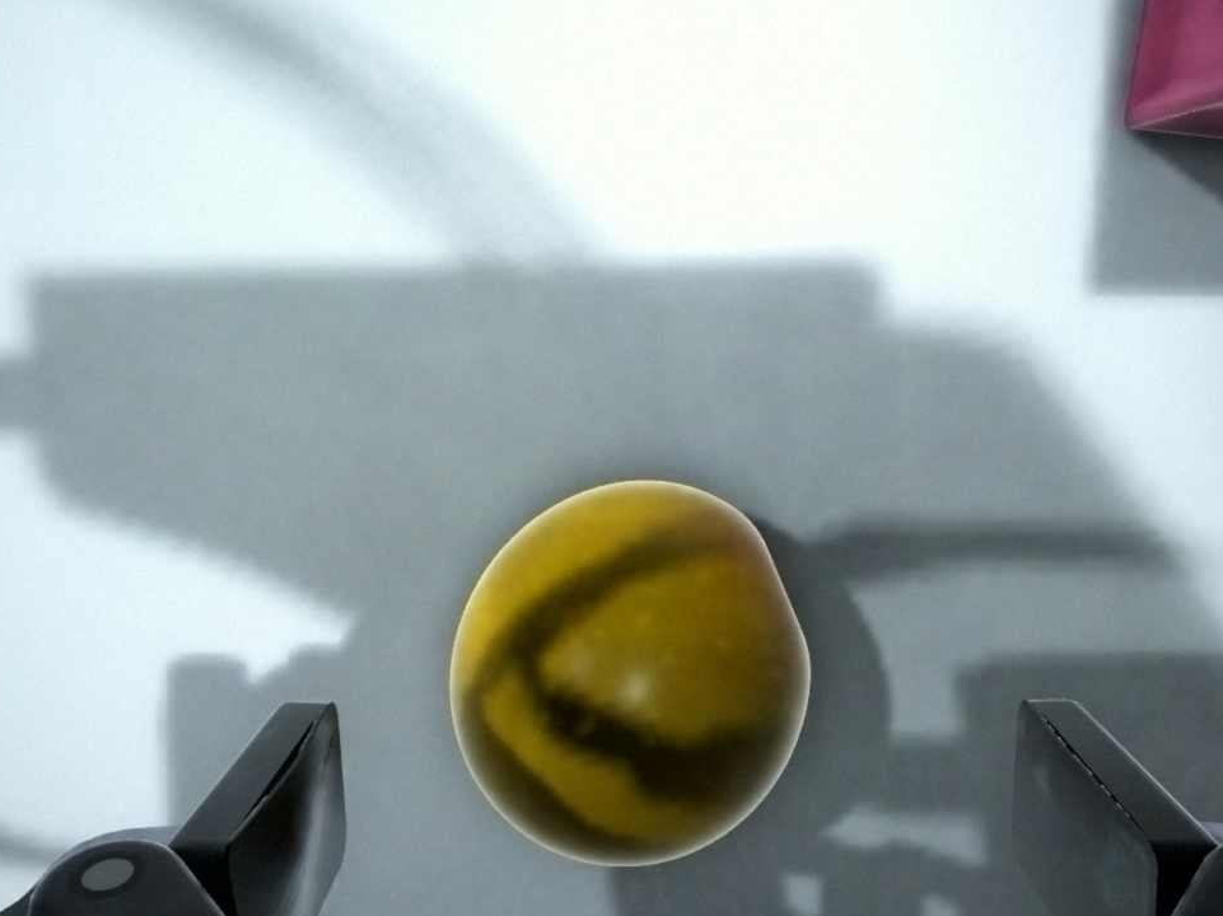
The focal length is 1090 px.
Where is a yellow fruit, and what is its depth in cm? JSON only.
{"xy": [597, 719], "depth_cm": 15.2}
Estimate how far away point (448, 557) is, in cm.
20.5
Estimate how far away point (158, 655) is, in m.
0.207
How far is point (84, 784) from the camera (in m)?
0.212
